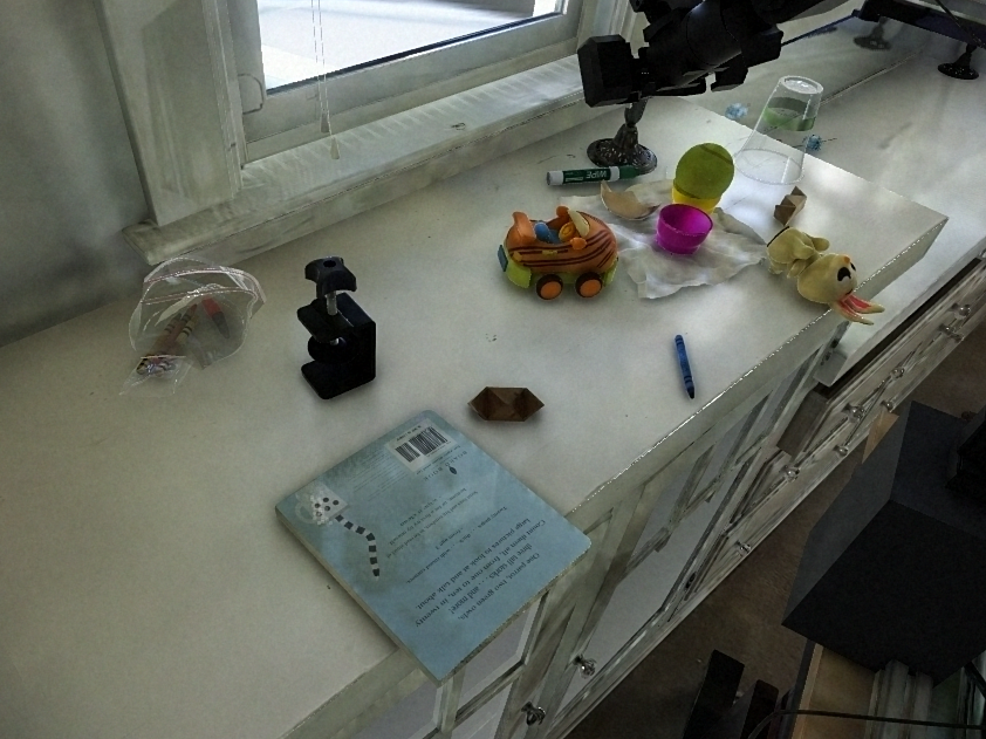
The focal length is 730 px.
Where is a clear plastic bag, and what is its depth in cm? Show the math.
Position in the image: (219, 313)
Edges: (132, 315), (236, 351)
Apparent size = √((236 - 132)² + (351 - 315)²) = 110 px
True size ≈ 9.2 cm
Depth = focal length · true size / apparent size = 730 · 9.2 / 110 = 61.1 cm
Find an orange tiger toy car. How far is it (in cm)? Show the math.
Position in the image: (595, 258)
Edges: (497, 256), (616, 249)
Apparent size = √((616 - 497)² + (256 - 249)²) = 119 px
True size ≈ 12.2 cm
Depth = focal length · true size / apparent size = 730 · 12.2 / 119 = 74.8 cm
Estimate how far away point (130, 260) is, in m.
0.707
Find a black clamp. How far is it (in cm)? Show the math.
Position in the image: (351, 355)
Edges: (307, 329), (375, 324)
Apparent size = √((375 - 307)² + (329 - 324)²) = 68 px
True size ≈ 5.8 cm
Depth = focal length · true size / apparent size = 730 · 5.8 / 68 = 62.3 cm
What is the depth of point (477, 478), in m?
0.576
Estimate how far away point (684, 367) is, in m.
0.689
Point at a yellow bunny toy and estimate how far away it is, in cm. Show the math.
Position in the image: (834, 282)
Edges: (774, 237), (874, 312)
Apparent size = √((874 - 774)² + (312 - 237)²) = 125 px
True size ≈ 13.0 cm
Depth = focal length · true size / apparent size = 730 · 13.0 / 125 = 75.9 cm
